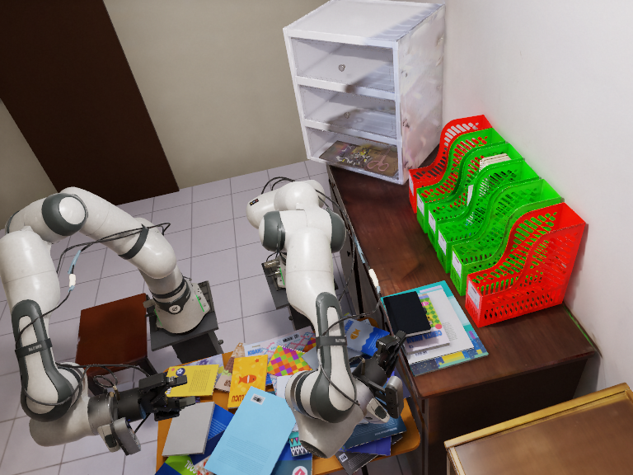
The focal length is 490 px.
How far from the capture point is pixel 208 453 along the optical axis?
1.34 meters

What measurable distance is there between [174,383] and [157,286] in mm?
463

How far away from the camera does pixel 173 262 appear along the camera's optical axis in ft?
4.68

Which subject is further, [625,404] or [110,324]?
[110,324]

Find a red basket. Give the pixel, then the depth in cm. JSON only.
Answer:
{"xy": [574, 225], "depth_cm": 113.6}

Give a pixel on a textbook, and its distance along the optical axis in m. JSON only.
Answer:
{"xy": [482, 352], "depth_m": 1.245}

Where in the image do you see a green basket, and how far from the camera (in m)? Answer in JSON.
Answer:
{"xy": [518, 157], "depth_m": 1.380}

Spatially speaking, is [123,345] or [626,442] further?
[123,345]

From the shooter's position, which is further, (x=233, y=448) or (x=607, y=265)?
(x=233, y=448)

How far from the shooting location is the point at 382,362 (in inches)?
45.76

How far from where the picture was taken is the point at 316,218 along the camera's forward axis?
121.1 centimetres

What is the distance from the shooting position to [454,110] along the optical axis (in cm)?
179.5

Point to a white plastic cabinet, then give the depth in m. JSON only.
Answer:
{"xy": [354, 78], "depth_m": 1.654}

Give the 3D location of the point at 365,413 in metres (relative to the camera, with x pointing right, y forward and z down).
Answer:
(0.109, 1.092, 0.390)

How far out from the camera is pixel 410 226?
1650 millimetres

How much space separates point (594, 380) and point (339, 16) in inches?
54.38

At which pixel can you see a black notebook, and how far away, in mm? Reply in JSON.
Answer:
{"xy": [407, 322], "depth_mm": 1260}

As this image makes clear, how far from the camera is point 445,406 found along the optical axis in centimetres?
127.9

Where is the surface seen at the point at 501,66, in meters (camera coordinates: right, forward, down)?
(0.518, 1.380, -0.479)

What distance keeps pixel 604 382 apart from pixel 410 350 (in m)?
0.48

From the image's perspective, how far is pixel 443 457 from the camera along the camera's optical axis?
4.832 ft

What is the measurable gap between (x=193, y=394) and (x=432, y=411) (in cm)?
71.1
